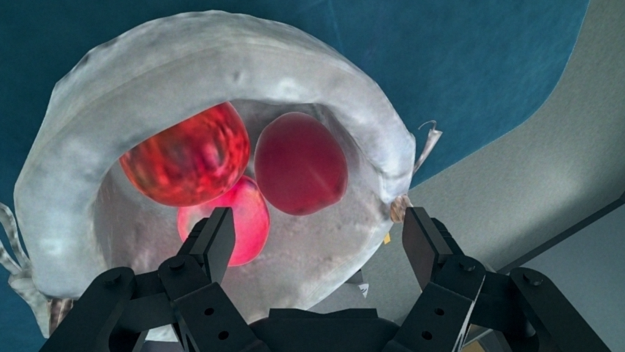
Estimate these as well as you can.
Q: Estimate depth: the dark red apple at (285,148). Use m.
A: 0.208 meters.
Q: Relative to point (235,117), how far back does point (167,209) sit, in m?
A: 0.081 meters.
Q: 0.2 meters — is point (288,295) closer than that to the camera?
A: No.
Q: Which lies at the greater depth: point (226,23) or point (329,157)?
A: Point (329,157).
